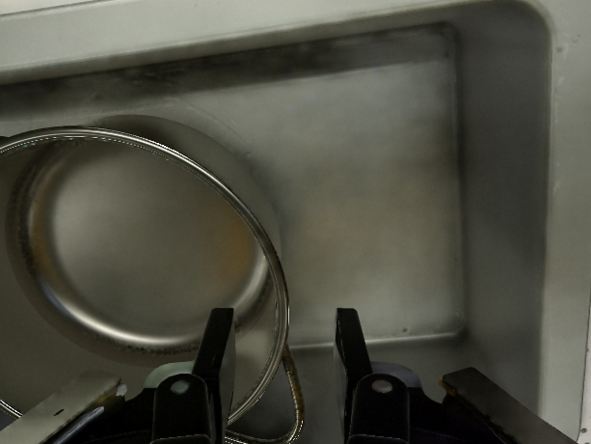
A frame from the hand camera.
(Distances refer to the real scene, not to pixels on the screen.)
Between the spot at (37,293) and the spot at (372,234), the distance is 15.6cm.
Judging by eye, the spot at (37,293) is 25.1cm from the camera.
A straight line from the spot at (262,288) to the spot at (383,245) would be 5.8cm long.
